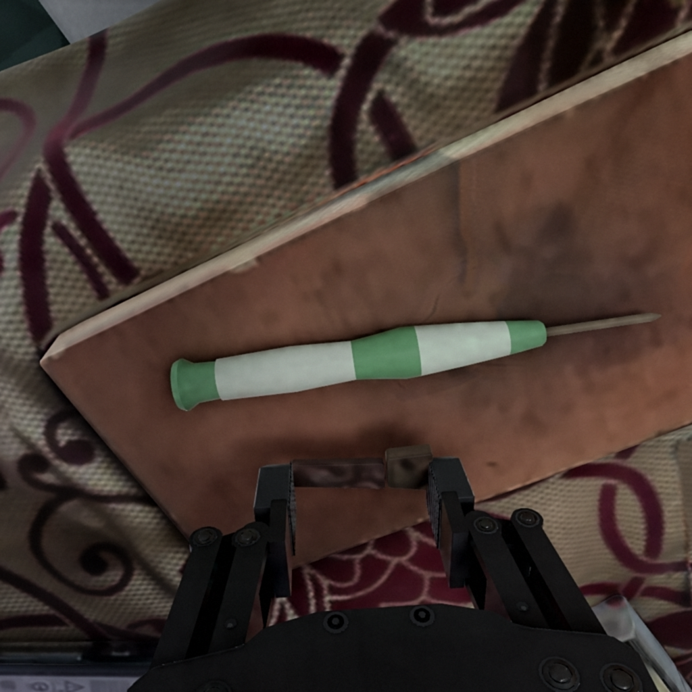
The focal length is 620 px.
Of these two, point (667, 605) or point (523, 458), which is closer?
point (523, 458)

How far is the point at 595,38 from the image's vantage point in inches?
6.18

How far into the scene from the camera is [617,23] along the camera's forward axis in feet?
0.510

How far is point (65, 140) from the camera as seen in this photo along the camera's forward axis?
180 mm

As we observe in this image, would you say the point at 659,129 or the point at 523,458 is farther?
the point at 523,458

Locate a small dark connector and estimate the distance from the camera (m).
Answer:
(312, 470), 0.169 m

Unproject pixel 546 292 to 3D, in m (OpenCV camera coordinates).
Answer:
(0.056, -0.015, 0.174)

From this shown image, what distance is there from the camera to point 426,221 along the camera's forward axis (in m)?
0.161

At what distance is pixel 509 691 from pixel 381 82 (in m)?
0.140

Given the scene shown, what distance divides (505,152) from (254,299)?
76mm

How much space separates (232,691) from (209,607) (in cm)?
3.9

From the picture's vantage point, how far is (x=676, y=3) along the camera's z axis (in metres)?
0.154

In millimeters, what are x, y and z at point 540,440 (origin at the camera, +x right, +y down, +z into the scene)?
(63, 30, 200)

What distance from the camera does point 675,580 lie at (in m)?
0.267

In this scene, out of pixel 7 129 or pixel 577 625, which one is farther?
pixel 7 129

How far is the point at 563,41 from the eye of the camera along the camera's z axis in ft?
0.515

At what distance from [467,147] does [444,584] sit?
0.183 m

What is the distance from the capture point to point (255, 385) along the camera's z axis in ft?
0.554
